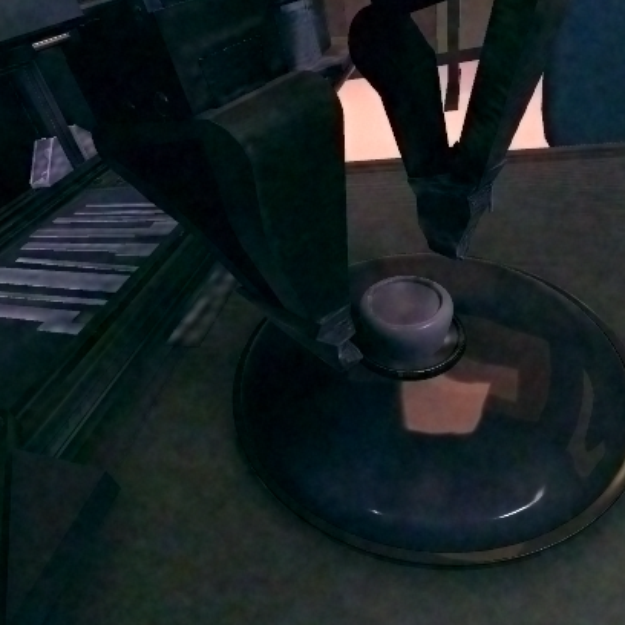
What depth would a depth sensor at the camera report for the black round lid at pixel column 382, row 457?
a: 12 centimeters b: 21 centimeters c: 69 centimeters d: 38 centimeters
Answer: a
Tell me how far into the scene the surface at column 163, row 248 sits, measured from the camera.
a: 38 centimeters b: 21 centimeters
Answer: b
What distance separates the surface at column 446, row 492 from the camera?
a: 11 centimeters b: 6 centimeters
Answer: a
